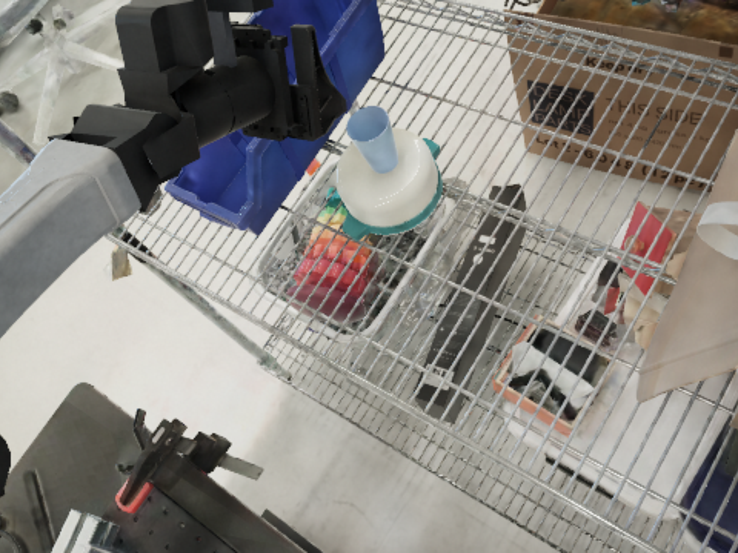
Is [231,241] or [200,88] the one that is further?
[231,241]

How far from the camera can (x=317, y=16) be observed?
100.7cm

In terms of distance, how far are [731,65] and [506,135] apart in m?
0.93

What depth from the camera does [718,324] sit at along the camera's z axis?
587 mm

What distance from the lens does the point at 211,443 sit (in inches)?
32.23

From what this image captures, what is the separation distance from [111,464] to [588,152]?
4.050 ft

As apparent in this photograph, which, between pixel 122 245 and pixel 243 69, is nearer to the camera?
pixel 243 69

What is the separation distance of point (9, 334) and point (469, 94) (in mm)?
1410

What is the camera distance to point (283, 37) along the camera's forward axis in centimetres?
60.9

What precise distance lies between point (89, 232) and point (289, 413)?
1.16 meters

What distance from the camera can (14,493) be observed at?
82.0 centimetres

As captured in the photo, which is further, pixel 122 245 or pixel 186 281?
pixel 122 245

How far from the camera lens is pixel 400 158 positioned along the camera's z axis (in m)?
0.84

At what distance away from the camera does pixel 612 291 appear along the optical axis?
44.16 inches

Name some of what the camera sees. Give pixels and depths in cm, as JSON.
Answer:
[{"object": "white strap", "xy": [711, 228], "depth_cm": 62.0}, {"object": "white bowl", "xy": [369, 208], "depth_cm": 83.1}, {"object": "light blue cup", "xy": [378, 152], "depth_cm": 79.8}]

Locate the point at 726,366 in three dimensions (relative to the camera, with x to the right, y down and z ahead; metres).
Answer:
(0.261, 0.066, 0.535)

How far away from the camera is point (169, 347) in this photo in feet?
5.78

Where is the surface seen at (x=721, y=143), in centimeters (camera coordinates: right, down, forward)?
(68.7, -26.0, 142.7)
